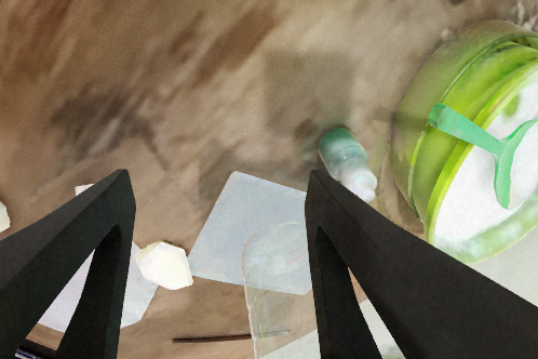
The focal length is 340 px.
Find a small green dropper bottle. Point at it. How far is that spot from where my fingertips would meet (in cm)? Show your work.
Where the fingertips would meet: pixel (219, 188), depth ≈ 9.1 cm
Small green dropper bottle: pixel (338, 147), depth ≈ 18.1 cm
Ahead = object depth - fingertip depth = 18.1 - 9.1 = 9.0 cm
Right of the fingertips ≈ 6.2 cm
Down from the fingertips ≈ -1.2 cm
Total distance = sqrt(ahead^2 + right^2 + down^2) = sqrt(9.0^2 + 6.2^2 + (-1.2)^2) = 11.0 cm
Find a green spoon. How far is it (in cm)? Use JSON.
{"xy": [524, 159], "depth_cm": 17.7}
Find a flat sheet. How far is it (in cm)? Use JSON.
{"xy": [241, 196], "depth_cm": 21.2}
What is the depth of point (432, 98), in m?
0.162
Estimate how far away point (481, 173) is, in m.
0.186
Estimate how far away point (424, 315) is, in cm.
3.3
